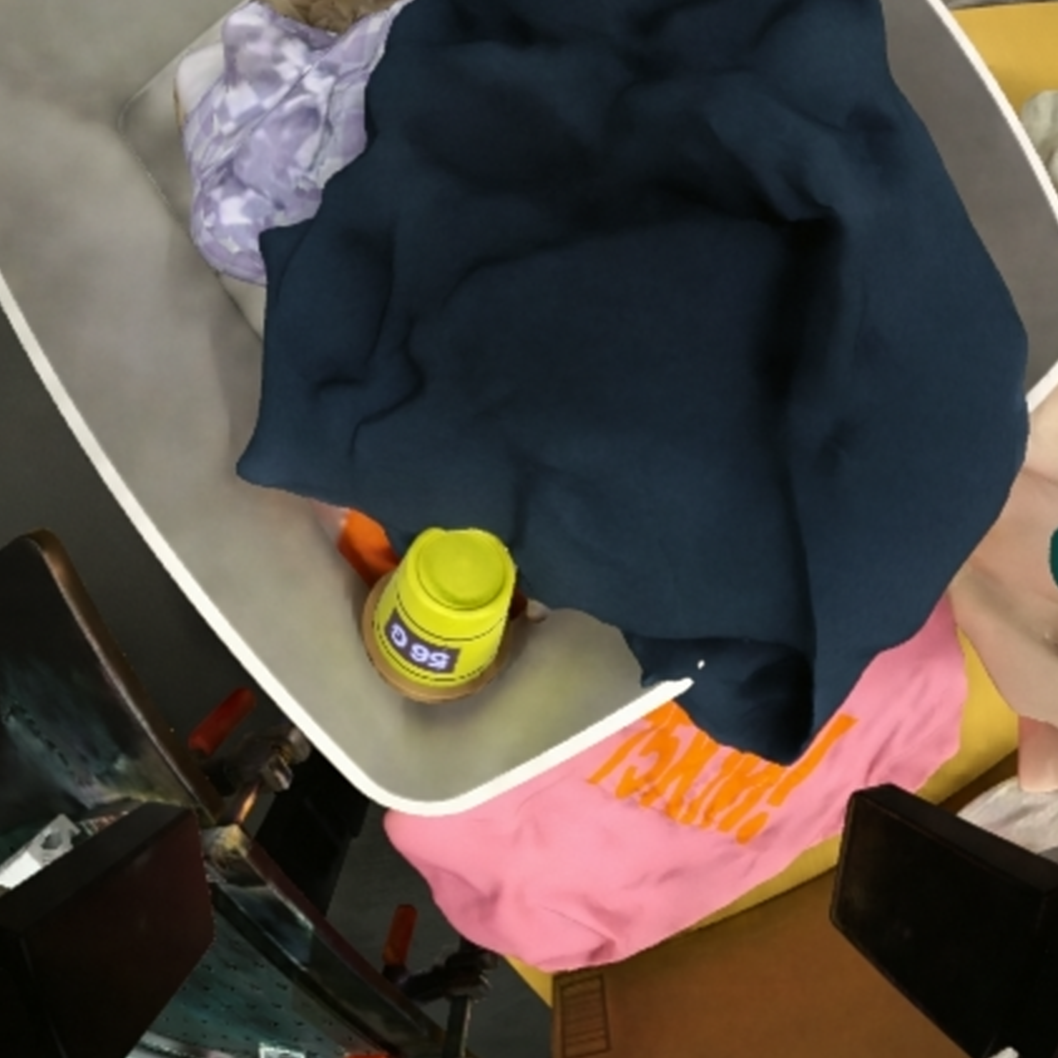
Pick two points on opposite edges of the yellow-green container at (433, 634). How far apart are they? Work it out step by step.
Actual size ≈ 4.0 cm
Edge pixels: (384, 591), (504, 621)
Size in pixels = √((504 − 384)² + (621 − 591)²) = 124 px
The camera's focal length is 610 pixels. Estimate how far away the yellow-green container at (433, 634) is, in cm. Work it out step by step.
Depth = focal length × actual size ÷ size in pixels = 610 × 4.0 ÷ 124 = 19.7 cm
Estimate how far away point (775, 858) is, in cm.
33.7
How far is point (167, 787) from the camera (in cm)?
27.3
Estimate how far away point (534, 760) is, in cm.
16.3
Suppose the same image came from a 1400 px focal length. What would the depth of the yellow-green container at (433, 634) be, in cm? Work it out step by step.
Depth = focal length × actual size ÷ size in pixels = 1400 × 4.0 ÷ 124 = 45.2 cm
